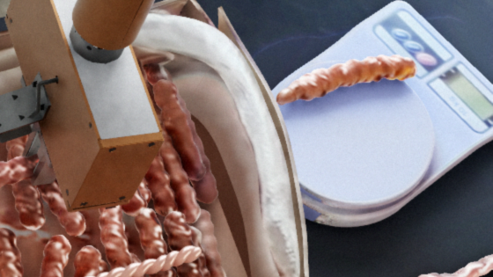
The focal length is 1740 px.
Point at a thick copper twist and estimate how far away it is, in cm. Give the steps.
Position in the image: (396, 65)
Edge pixels: (280, 90), (414, 62)
Size in the image = sqrt((414 - 280)**2 + (90 - 62)**2) = 137 px
Physical size ~ 11.6 cm
Depth = focal length * physical size / size in the image = 1740 * 11.6 / 137 = 147.3 cm
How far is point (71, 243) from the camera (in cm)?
126.1
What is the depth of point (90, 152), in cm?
107.7
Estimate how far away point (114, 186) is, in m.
1.114
